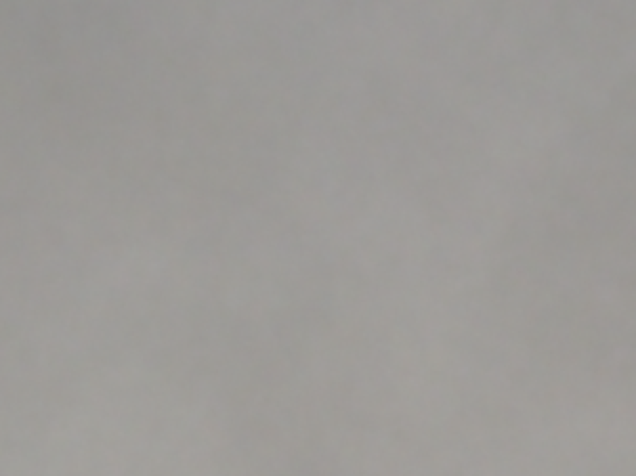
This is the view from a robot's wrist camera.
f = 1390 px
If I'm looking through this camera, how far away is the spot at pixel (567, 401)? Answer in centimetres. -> 38.7cm
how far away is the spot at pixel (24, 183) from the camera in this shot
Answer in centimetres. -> 31.0cm
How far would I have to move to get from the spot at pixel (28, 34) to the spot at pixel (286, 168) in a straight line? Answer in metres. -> 0.069m
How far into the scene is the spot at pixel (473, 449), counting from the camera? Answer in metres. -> 0.385m
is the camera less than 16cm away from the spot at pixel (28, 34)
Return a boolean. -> false
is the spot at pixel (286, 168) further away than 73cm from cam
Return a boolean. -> false
